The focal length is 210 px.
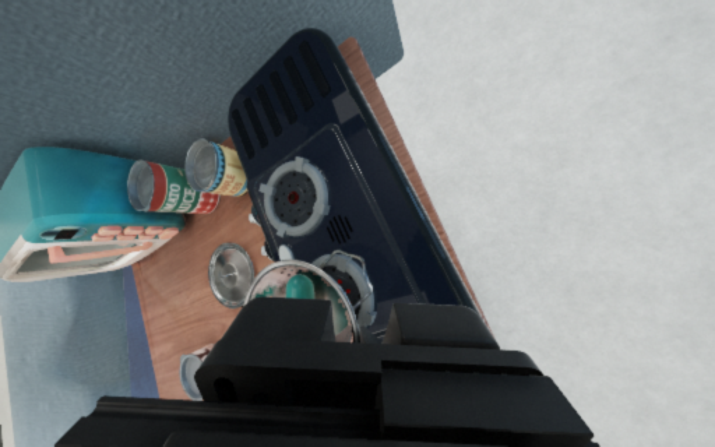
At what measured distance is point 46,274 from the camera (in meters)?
0.327

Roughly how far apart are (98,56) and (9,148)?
7.05 inches

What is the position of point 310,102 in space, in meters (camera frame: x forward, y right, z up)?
(0.220, -0.049, 0.126)

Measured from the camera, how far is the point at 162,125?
0.290 meters

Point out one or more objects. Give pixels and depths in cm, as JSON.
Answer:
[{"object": "tomato sauce can", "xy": [171, 196], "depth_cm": 27.5}, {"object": "silver lid", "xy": [224, 281], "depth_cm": 32.4}]

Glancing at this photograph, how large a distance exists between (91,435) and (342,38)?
367 mm

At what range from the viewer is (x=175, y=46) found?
21.7cm

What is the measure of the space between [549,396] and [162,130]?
0.435m

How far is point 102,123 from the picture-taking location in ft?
0.849

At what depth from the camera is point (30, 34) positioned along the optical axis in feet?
0.568

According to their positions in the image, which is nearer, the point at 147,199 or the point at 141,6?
the point at 141,6

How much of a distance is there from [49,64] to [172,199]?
147 millimetres

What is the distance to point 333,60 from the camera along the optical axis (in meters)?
0.212

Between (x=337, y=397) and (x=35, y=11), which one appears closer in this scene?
(x=337, y=397)

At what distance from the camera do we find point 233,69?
0.849ft

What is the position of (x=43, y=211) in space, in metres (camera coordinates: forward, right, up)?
(0.227, -0.339, 0.013)

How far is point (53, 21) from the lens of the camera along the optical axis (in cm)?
17.2

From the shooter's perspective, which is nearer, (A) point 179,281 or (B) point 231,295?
(B) point 231,295
